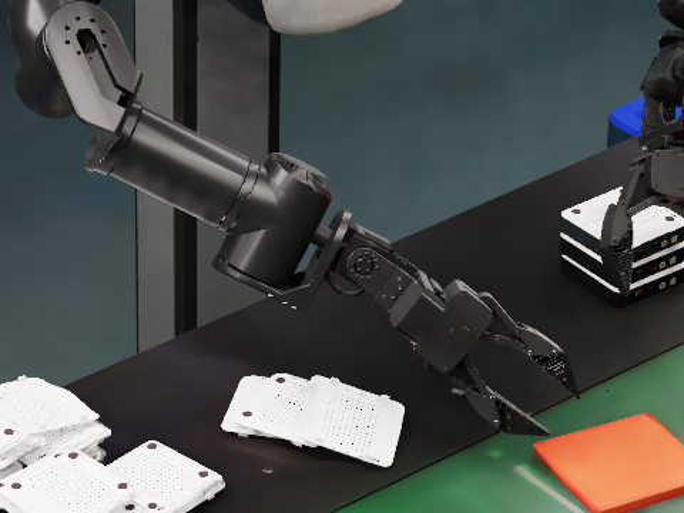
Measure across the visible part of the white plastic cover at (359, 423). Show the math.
Physical size ≈ 10.2 cm
Edge pixels: (303, 404), (398, 436)
Apparent size = √((398 − 303)² + (436 − 404)²) = 100 px
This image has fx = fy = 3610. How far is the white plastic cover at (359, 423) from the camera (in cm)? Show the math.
Depth = focal length × physical size ÷ apparent size = 3610 × 10.2 ÷ 100 = 368.2 cm
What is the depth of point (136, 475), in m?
3.57
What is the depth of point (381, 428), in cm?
367.7
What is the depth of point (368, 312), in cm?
387.9
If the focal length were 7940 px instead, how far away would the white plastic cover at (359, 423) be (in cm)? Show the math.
Depth = focal length × physical size ÷ apparent size = 7940 × 10.2 ÷ 100 = 809.9 cm
